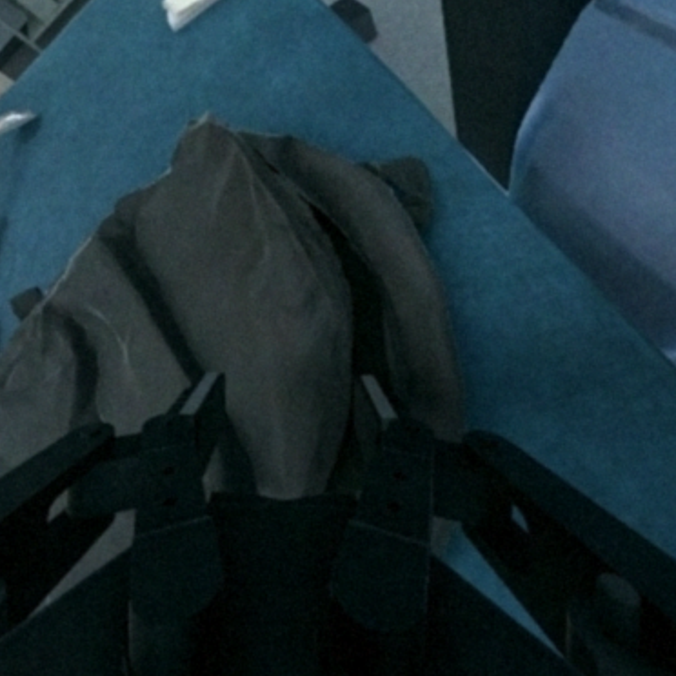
**Question:** The ladle at (19, 117) vs the surface at (646, 664): how much deeper into the scene is the first? Answer in a sentence.
**Answer:** The range offset of the ladle at (19, 117) beyond the surface at (646, 664) is 30.3 cm.

**Question:** The surface at (480, 75) vs the surface at (202, 417): how much deeper into the scene is the first? Answer in a sentence.
**Answer:** The range offset of the surface at (480, 75) beyond the surface at (202, 417) is 30.0 cm.

**Question:** The surface at (79, 407) vs the surface at (455, 400): how much deeper into the scene is the first? Answer in a sentence.
**Answer:** The range offset of the surface at (79, 407) beyond the surface at (455, 400) is 10.3 cm.

**Question:** From the camera's point of view, is the surface at (217, 340) more than 40 cm away? Return a boolean.
**Answer:** False

**Question:** From this vantage point, how far off is the surface at (257, 429)? Answer in a sentence.
**Answer:** Along the camera's viewing axis, the surface at (257, 429) is 23.8 cm out.

**Question:** Taking depth into account, what's the distance between the ladle at (19, 117) and the surface at (480, 75)? Answer in a sentence.
**Answer:** A straight line from the ladle at (19, 117) to the surface at (480, 75) would be 62.8 cm long.

